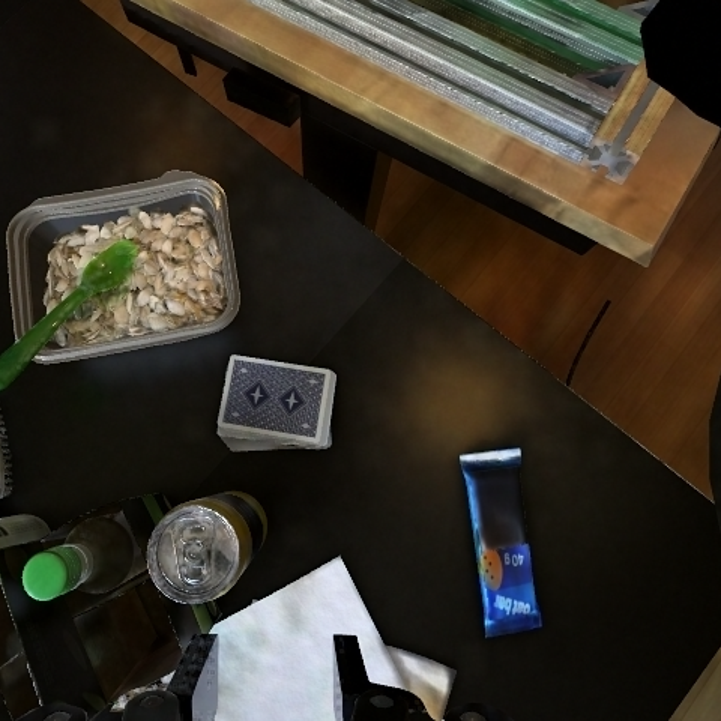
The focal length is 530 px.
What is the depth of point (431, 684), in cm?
41.1
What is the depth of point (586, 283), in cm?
123.4
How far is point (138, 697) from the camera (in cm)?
11.8
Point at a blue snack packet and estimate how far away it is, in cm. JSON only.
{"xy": [499, 564], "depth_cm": 41.4}
